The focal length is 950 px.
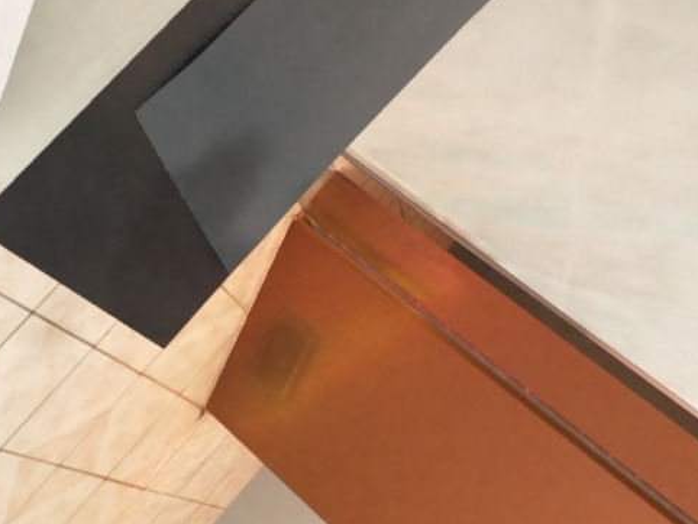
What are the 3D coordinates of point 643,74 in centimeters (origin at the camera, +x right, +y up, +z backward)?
(24.3, 15.5, -78.8)

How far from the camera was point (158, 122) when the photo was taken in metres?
0.486

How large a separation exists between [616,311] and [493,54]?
56.7cm

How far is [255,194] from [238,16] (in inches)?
6.39

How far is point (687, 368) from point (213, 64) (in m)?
1.070

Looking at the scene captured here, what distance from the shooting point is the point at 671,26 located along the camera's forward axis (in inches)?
27.74

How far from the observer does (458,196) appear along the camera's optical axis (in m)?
1.470

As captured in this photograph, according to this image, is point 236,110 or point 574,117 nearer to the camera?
point 236,110

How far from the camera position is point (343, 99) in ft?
2.096

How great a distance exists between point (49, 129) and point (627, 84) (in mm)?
635

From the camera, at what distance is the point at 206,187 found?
1.860ft

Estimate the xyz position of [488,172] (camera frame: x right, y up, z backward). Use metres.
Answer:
(0.186, 0.120, -1.276)

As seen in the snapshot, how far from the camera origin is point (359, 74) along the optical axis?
0.635m

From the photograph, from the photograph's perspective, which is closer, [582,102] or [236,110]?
[236,110]

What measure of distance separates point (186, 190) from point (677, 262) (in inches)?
27.50

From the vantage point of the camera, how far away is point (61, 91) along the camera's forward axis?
0.935 feet

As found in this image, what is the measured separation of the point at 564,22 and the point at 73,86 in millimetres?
603

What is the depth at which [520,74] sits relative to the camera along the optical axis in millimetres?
953

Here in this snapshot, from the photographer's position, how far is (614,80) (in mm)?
830

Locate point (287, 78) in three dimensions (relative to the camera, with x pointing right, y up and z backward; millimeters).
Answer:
(-37, 110, -562)
